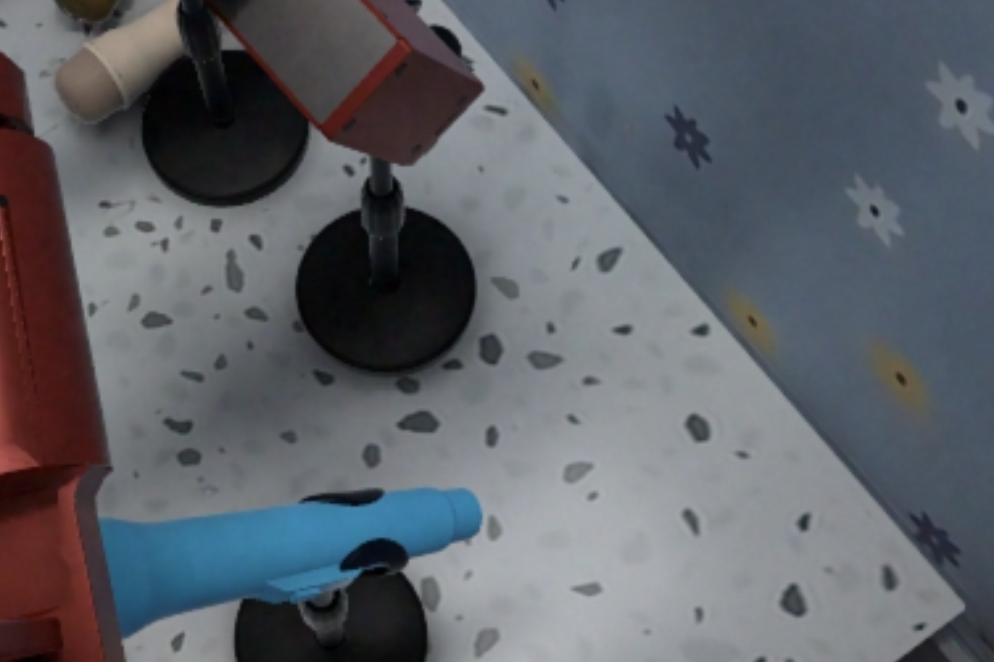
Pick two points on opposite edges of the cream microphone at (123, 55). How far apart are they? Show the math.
True size ≈ 4.7 cm
Edges: (109, 29), (144, 92)
Size in pixels = sqrt((144 - 109)^2 + (92 - 29)^2) = 72 px
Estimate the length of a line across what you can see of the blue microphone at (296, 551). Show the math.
True size ≈ 3.9 cm
Edges: (287, 504), (306, 601)
Size in pixels = sqrt((306 - 287)^2 + (601 - 504)^2) = 99 px
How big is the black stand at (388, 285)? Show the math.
True size ≈ 11.4 cm
Edges: (335, 363), (436, 218)
Size in pixels = sqrt((436 - 335)^2 + (363 - 218)^2) = 177 px
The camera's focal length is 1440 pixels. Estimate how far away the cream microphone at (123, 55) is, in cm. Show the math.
Distance = focal length * true size / size in pixels = 1440 * 4.7 / 72 = 94.0 cm
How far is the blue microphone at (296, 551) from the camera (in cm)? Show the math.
Distance = focal length * true size / size in pixels = 1440 * 3.9 / 99 = 56.7 cm
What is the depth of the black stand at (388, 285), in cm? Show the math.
Distance = focal length * true size / size in pixels = 1440 * 11.4 / 177 = 92.7 cm
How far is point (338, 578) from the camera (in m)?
0.583
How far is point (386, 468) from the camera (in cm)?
88.3
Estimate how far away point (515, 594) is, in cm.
85.1
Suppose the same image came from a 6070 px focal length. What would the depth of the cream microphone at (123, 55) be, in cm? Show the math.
Distance = focal length * true size / size in pixels = 6070 * 4.7 / 72 = 396.2 cm
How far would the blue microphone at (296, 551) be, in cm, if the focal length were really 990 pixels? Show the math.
Distance = focal length * true size / size in pixels = 990 * 3.9 / 99 = 39.0 cm
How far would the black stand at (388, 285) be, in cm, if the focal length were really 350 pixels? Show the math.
Distance = focal length * true size / size in pixels = 350 * 11.4 / 177 = 22.5 cm
